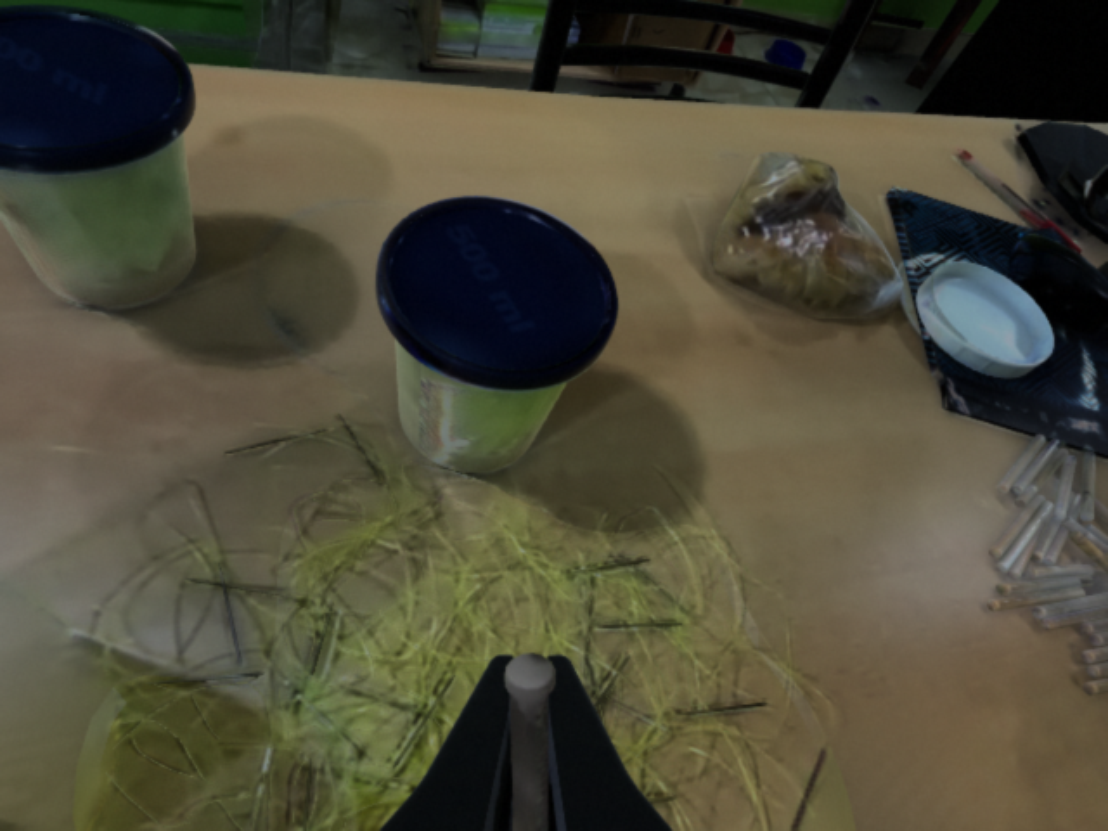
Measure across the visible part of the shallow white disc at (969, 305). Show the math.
Physical size: about 10.0 cm
Edges: (935, 271), (1032, 368)
Apparent size = sqrt((1032 - 935)^2 + (368 - 271)^2) = 137 px
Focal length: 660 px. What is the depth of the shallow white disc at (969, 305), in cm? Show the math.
Distance from the camera = focal length * physical size / apparent size = 660 * 10.0 / 137 = 48.2 cm
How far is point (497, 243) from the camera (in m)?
0.298
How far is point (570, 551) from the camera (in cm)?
33.1
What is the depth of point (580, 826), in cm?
6.2
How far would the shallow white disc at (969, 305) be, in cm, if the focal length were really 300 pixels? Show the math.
Distance from the camera = focal length * physical size / apparent size = 300 * 10.0 / 137 = 21.9 cm
